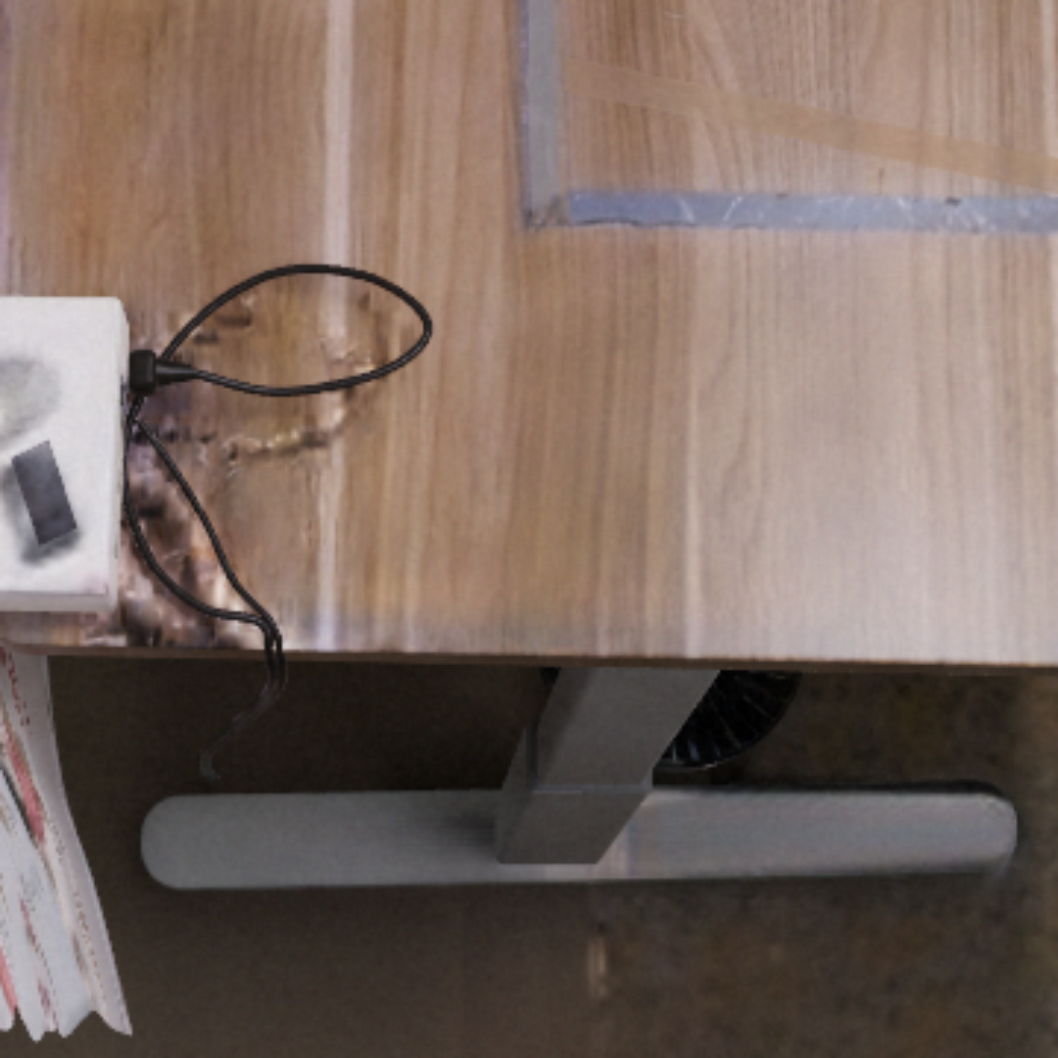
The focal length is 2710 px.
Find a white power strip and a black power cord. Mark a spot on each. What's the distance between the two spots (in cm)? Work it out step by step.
White power strip: pixel (54, 498), depth ≈ 122.1 cm
Black power cord: pixel (163, 374), depth ≈ 124.4 cm
Difference across the image ≈ 7.5 cm
Depth difference = 124.4 - 122.1 = 2.3 cm
Straight-line distance = √(difference across the image² + depth difference²) = √(7.5² + 2.3²) = 7.8 cm
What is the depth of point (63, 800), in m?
1.597
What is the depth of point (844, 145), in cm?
129.8
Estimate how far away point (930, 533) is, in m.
1.256
